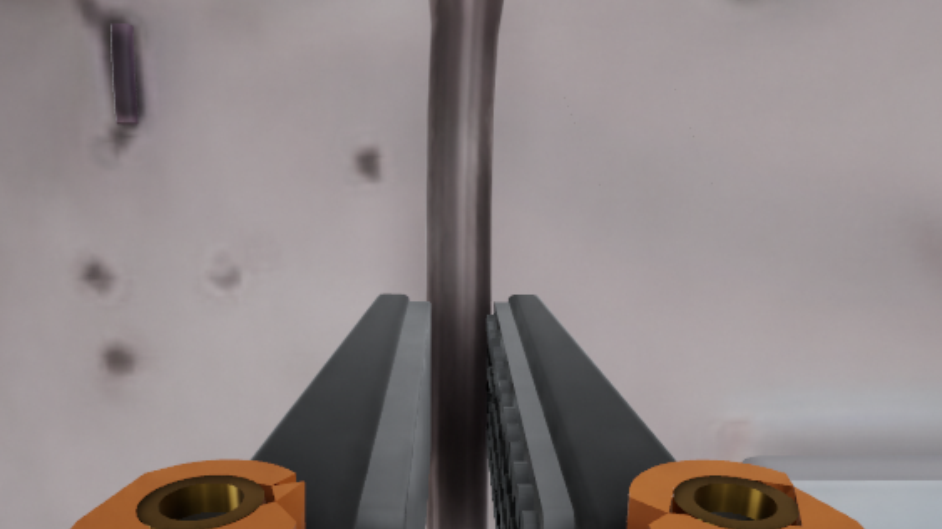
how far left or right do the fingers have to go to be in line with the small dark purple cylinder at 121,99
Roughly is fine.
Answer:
7 cm to the left
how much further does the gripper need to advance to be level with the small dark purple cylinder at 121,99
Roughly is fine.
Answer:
Roughly 7 cm
